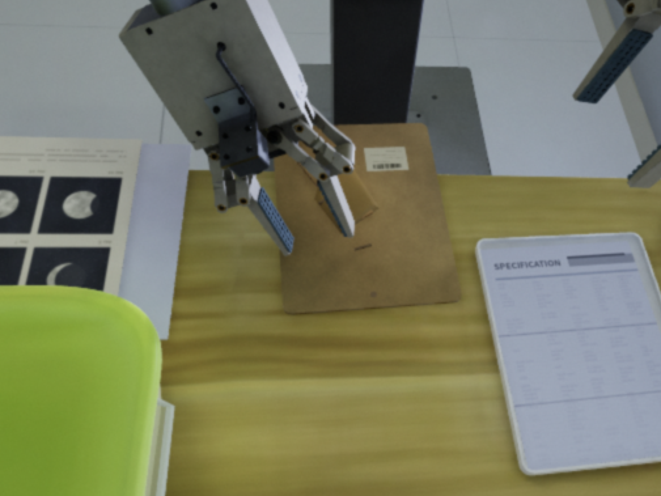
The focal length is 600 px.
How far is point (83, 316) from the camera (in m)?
0.419
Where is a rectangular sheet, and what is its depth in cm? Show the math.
Position in the image: (576, 371)
Endpoints: (566, 244), (615, 461)
Size in pixels = √((615 - 566)² + (461 - 244)²) = 222 px
Actual size ≈ 20.6 cm
Distance = focal length × actual size / size in pixels = 600 × 20.6 / 222 = 55.7 cm
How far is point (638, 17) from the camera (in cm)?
35.9
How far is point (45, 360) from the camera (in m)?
0.401
